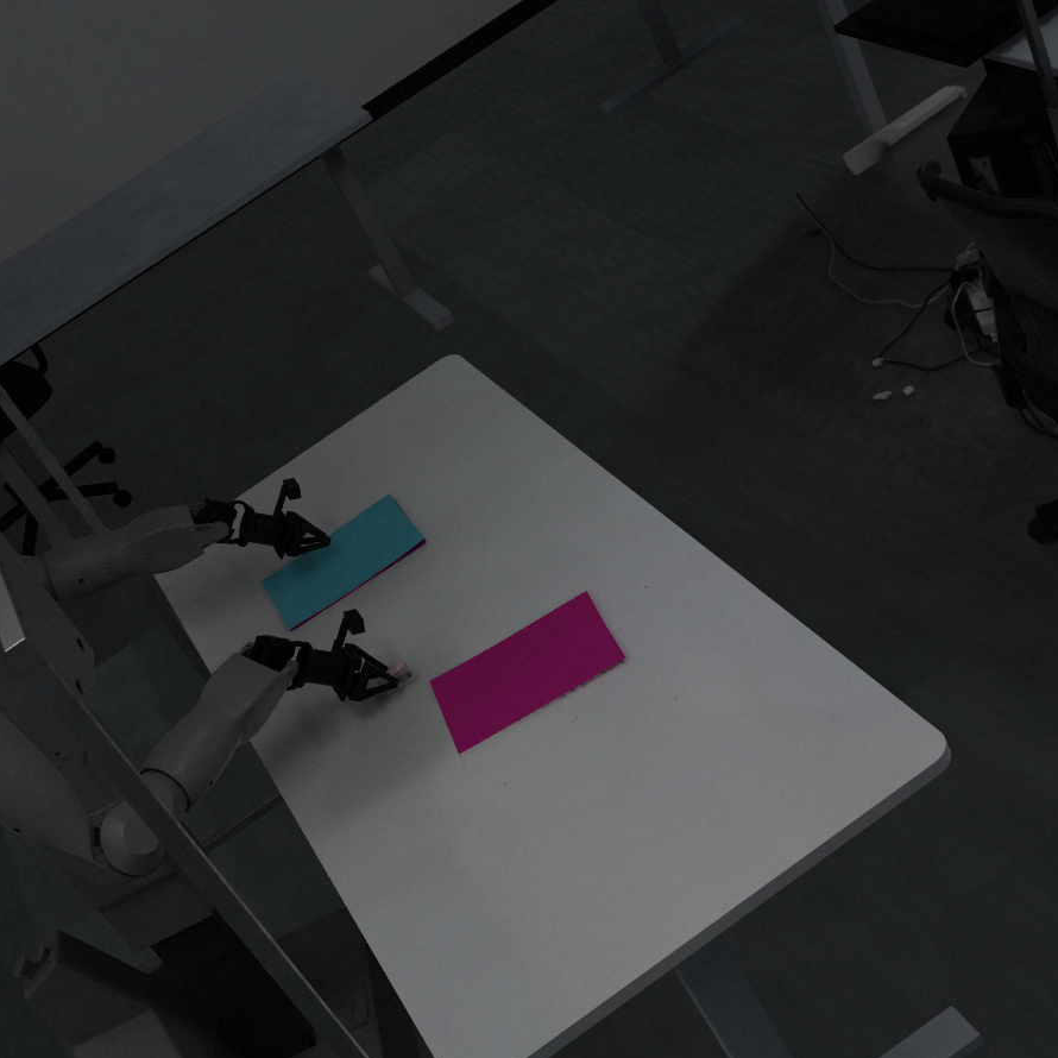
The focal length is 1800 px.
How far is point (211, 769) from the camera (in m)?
2.736
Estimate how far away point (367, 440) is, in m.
3.753
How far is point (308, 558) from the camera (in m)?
3.495
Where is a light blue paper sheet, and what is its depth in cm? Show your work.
Location: (290, 589)
Edge pixels: (276, 606), (407, 517)
Size in the image = √((407 - 276)² + (606 - 517)²) = 158 px
Actual size ≈ 30.2 cm
Depth = focal length · actual size / size in the image = 1800 · 30.2 / 158 = 344.1 cm
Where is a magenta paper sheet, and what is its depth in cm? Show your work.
Location: (482, 681)
Edge pixels: (444, 717), (606, 624)
Size in the image = √((606 - 444)² + (717 - 624)²) = 187 px
Actual size ≈ 30.3 cm
Depth = focal length · actual size / size in the image = 1800 · 30.3 / 187 = 291.7 cm
